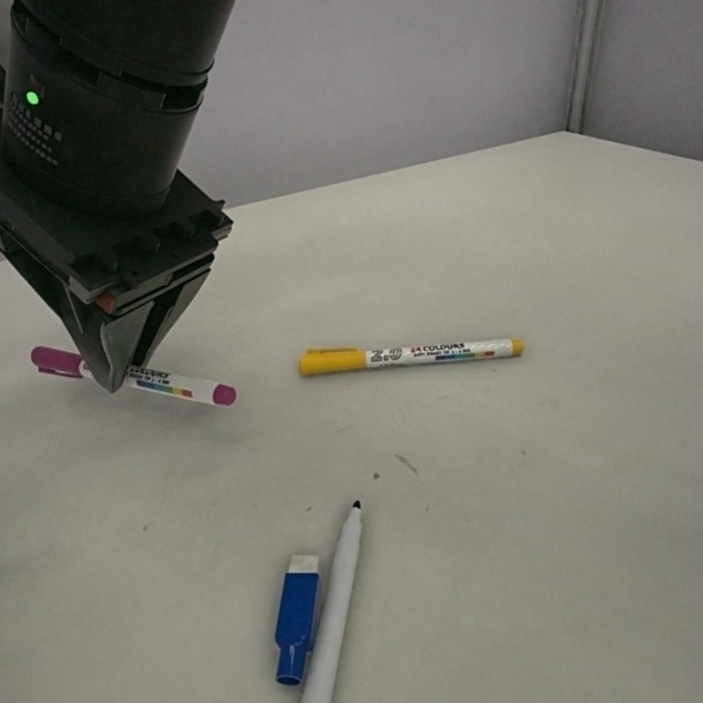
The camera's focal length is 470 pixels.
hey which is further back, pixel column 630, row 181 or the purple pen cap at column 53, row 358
pixel column 630, row 181

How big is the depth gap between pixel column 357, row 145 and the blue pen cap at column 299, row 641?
about 48.0 centimetres

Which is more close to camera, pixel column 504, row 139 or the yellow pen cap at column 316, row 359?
the yellow pen cap at column 316, row 359

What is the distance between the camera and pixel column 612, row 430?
about 23.3 centimetres

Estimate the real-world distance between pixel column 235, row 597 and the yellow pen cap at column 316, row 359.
about 14.0 centimetres

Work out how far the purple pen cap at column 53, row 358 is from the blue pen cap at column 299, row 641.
about 20.2 centimetres

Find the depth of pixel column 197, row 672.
about 17.1 centimetres

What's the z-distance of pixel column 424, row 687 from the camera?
about 15.8 centimetres

